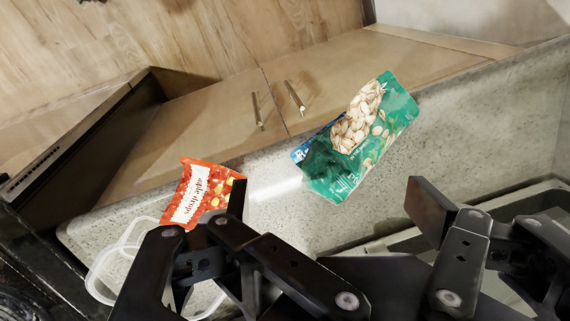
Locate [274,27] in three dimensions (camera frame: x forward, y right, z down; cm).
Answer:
(116.4, -4.3, -52.7)

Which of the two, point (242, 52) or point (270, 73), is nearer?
point (270, 73)

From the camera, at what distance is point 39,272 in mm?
423

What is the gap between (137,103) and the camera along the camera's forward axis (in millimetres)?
926

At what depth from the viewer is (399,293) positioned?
0.083 m

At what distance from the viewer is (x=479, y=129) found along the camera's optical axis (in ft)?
1.603

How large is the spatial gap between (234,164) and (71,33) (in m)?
1.040

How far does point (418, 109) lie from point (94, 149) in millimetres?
651

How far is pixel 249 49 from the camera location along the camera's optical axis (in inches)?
46.84

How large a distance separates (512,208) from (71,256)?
74.7 cm

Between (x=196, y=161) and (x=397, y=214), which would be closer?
(x=196, y=161)

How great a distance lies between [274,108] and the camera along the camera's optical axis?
70.1 centimetres

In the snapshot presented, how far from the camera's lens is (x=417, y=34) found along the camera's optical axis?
2.704ft

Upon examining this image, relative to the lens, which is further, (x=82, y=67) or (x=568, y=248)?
(x=82, y=67)

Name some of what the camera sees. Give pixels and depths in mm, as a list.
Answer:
- green sachet (339, 174): 412 mm
- oven (38, 140): 603 mm

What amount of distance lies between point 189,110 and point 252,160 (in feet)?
1.807

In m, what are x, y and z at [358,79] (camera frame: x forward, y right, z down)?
(0.684, 0.170, -0.188)

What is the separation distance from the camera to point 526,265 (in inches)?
4.50
